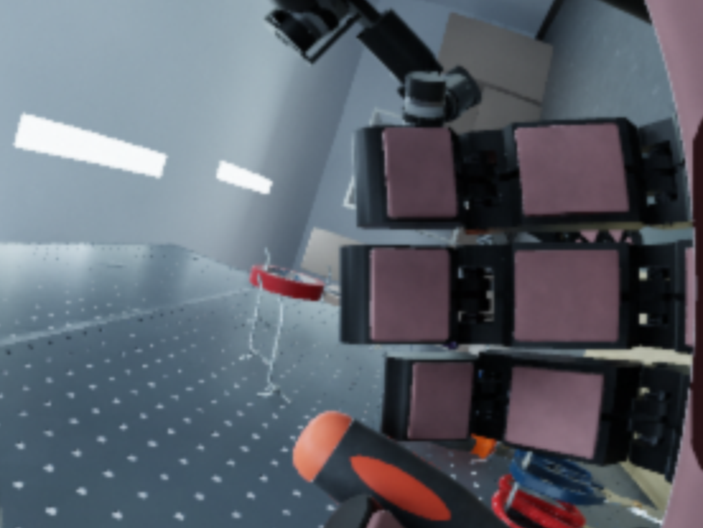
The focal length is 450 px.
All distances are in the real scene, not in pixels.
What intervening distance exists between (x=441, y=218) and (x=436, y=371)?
0.05 m

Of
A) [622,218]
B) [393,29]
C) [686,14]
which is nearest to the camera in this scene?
[686,14]

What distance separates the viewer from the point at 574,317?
108mm

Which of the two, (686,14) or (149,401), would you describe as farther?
(149,401)

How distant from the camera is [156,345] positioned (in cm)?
42.4

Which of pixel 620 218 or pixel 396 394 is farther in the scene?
pixel 396 394

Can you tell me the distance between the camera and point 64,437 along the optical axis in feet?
0.72

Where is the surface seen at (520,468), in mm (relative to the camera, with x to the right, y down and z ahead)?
(124, 139, 281)

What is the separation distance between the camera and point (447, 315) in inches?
4.54

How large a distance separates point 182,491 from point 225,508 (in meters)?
0.03

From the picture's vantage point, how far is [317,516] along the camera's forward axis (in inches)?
9.99

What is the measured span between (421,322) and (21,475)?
8.55 inches

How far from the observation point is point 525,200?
0.11 meters

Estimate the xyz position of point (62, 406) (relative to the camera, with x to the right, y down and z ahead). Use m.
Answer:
(-0.194, 0.096, 0.249)

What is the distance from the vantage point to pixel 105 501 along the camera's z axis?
18.7 centimetres

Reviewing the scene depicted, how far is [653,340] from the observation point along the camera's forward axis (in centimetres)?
10.6
